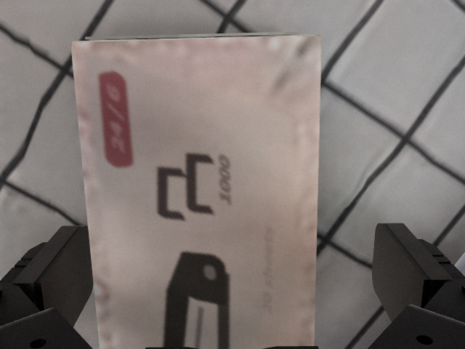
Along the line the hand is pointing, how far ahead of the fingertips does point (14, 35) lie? The approach depth from the fingertips to point (14, 35) is about 34 millimetres.
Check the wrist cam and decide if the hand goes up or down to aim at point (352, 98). In the wrist camera image, pointing straight at point (352, 98) requires the gripper to move up.
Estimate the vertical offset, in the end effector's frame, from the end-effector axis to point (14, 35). For the arm to point straight at point (14, 35), its up/down shift in the gripper frame is 63 millimetres up.
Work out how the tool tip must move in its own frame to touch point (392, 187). To bring the fingertips to point (392, 187), the gripper must move 61 millimetres right, 7 millimetres up and 37 millimetres forward.
